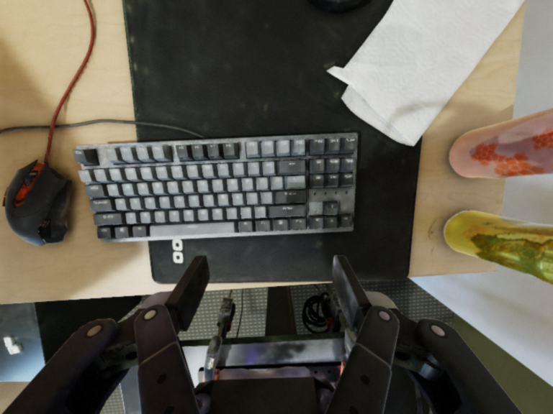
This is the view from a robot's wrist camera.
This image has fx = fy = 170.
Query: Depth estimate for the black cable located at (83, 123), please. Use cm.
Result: 24.0 centimetres
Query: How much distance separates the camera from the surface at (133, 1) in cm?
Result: 22.2 centimetres
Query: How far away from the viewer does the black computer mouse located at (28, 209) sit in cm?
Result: 22.4 centimetres
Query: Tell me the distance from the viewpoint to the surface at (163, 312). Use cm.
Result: 7.6 centimetres
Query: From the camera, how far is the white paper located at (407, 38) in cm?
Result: 22.9 centimetres
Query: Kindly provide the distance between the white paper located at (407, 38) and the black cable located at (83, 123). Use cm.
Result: 45.0 centimetres
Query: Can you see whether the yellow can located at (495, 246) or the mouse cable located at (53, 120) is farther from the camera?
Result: The mouse cable
